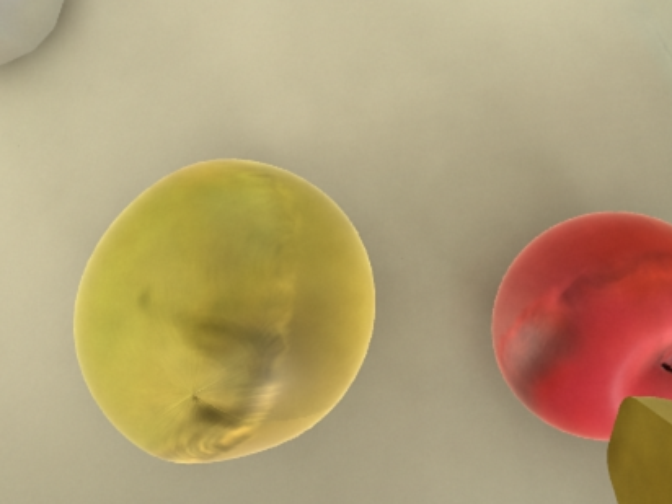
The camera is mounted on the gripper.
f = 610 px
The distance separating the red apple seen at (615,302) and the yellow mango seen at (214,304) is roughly 11.0cm.
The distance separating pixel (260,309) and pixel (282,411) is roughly 2.9cm.
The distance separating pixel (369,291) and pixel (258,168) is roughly 4.8cm.
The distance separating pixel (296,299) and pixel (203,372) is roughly 2.8cm.
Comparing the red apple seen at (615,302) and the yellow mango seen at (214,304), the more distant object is the red apple.
